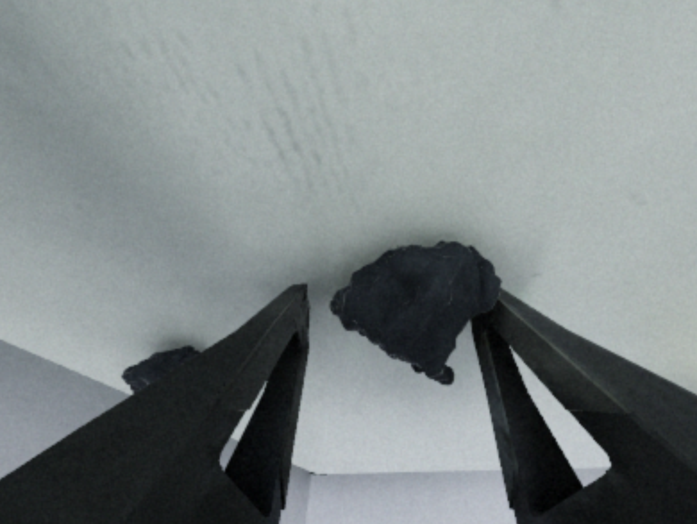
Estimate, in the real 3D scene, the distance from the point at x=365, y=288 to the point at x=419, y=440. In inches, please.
11.7in

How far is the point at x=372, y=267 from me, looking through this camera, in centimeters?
9.3cm

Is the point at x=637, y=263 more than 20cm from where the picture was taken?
Nope

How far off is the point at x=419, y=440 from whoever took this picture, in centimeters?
30.0cm

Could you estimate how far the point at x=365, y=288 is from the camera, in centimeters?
8.7cm

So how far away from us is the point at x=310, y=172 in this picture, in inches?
3.0in

